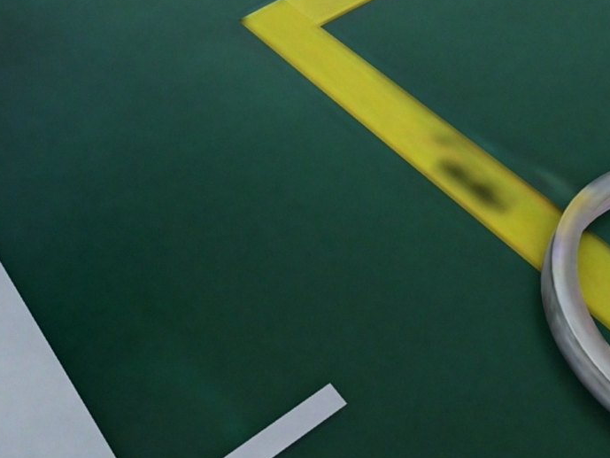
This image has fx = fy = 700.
Input: does the camera sit more than 400 millimeters from the spot at [576, 213]
Output: No.
Input: Does the spot at [579, 260] appear deeper in the image than the spot at [287, 418]?
Output: Yes.
Input: Range to the spot at [274, 434] in mm?
Output: Around 166 millimeters.
Input: i need the depth for the spot at [356, 62]
Measure in mm.
Output: Around 247 millimeters.
